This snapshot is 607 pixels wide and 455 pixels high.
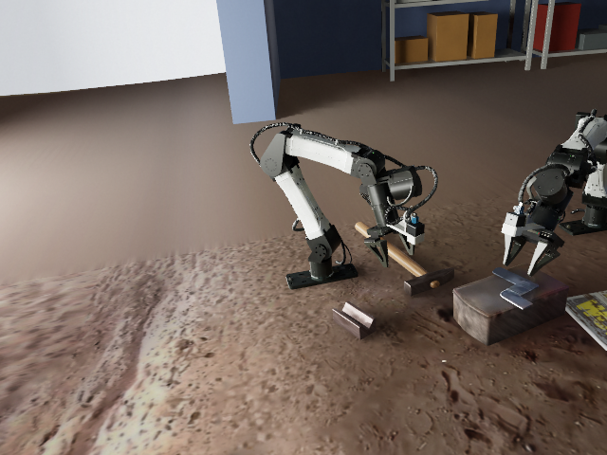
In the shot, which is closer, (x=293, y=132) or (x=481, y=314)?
(x=481, y=314)

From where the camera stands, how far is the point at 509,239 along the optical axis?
114.0 centimetres

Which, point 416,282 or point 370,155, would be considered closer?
point 370,155

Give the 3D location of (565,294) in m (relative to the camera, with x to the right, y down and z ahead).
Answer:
(0.602, 0.154, 1.178)

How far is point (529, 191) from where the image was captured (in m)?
1.08

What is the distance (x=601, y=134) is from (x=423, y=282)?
551mm

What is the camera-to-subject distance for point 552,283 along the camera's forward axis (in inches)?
46.71

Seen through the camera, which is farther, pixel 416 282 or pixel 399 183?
pixel 416 282

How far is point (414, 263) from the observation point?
142.5 centimetres

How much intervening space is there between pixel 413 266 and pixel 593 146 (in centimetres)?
52.2

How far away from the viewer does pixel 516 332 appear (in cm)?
115.8

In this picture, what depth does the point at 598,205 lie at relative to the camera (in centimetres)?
152.4

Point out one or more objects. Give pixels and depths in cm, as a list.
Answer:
- wooden handled hammer (428,279): 133.7 cm
- metal block (483,317): 111.3 cm

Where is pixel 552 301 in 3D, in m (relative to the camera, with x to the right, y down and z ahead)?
(0.568, 0.170, 1.171)

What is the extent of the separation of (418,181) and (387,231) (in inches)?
5.55

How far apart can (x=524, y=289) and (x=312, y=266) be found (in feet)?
1.79

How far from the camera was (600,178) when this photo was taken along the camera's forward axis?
138.9 centimetres

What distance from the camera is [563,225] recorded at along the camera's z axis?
1580 millimetres
